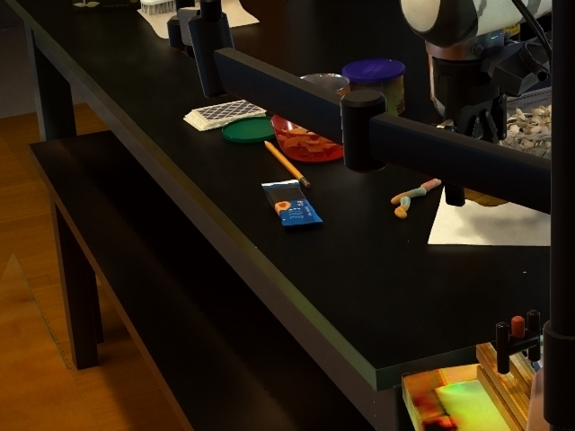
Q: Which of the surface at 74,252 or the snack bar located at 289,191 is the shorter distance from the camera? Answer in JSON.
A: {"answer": "snack bar located at 289,191"}
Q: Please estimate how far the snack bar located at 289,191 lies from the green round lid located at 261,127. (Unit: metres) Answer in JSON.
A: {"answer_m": 0.27}
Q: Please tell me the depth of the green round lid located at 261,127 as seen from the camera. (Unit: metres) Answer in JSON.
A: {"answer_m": 2.43}
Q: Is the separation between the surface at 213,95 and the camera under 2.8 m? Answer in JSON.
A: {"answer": true}
